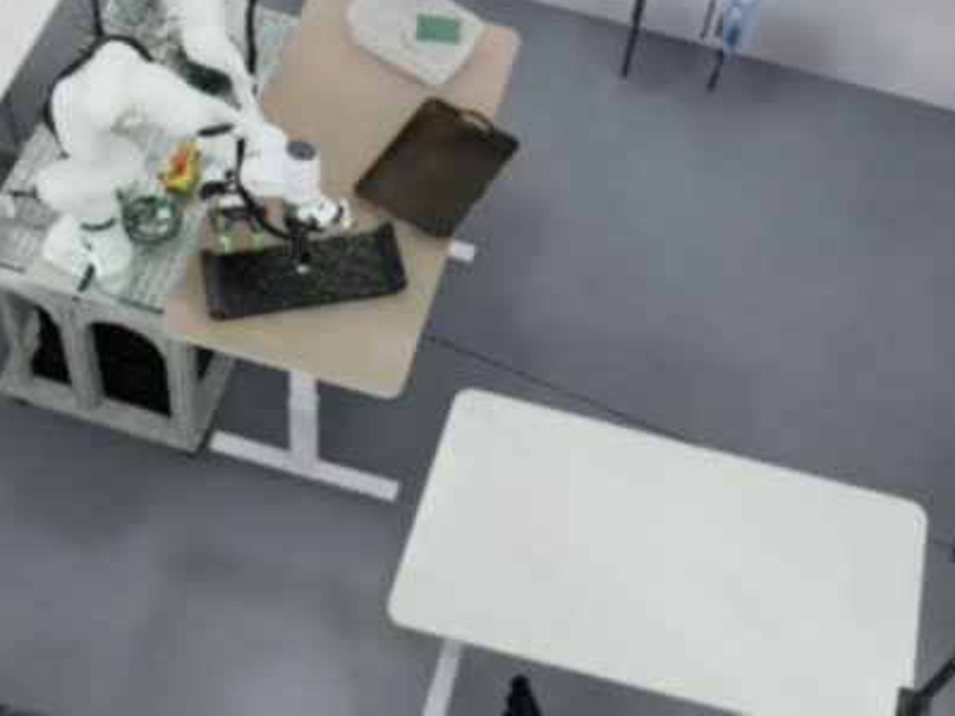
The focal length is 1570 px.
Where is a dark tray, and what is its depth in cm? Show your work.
Location: (434, 168)
Edge pixels: (395, 136), (478, 199)
Size in the image = sqrt((478 - 395)**2 + (199 - 136)**2) = 104 px
Physical size ~ 28.0 cm
Depth = focal length * physical size / size in the image = 1570 * 28.0 / 104 = 422.7 cm
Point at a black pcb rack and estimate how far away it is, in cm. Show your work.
Location: (214, 286)
Edge pixels: (203, 286), (401, 257)
Size in the image = sqrt((401 - 203)**2 + (286 - 257)**2) = 200 px
Physical size ~ 48.3 cm
Depth = focal length * physical size / size in the image = 1570 * 48.3 / 200 = 379.2 cm
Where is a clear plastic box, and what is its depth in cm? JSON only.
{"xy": [434, 65], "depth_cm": 410.8}
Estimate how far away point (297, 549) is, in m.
4.40
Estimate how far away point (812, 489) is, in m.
3.60
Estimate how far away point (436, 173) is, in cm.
404.2
